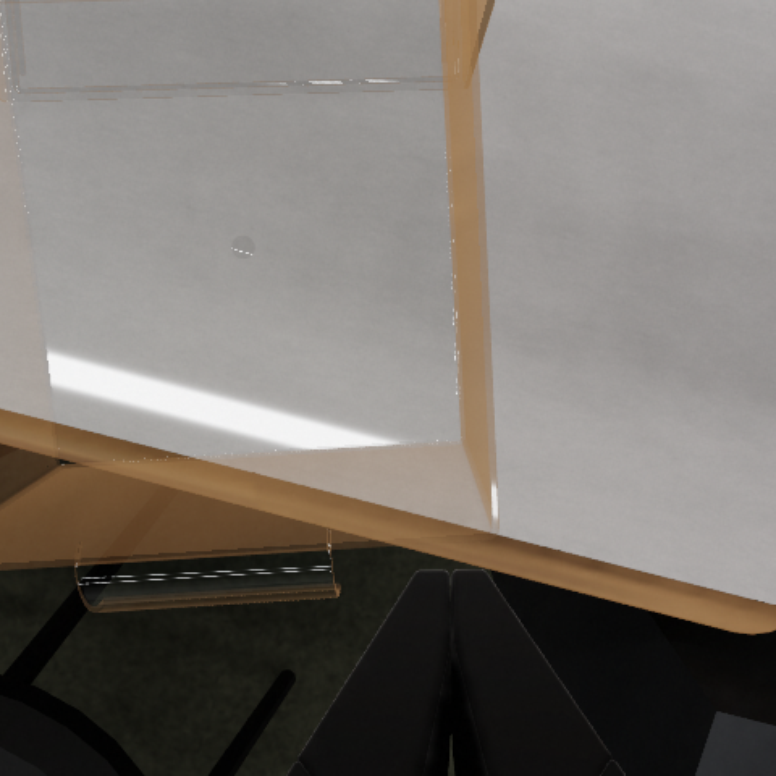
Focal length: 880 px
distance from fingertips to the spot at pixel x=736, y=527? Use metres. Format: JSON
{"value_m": 0.24}
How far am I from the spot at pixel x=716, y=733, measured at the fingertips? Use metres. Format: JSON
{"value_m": 0.27}
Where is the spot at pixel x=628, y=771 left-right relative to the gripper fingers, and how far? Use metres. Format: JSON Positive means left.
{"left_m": -0.09}
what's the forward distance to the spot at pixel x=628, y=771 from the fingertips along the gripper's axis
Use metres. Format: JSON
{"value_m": 0.19}
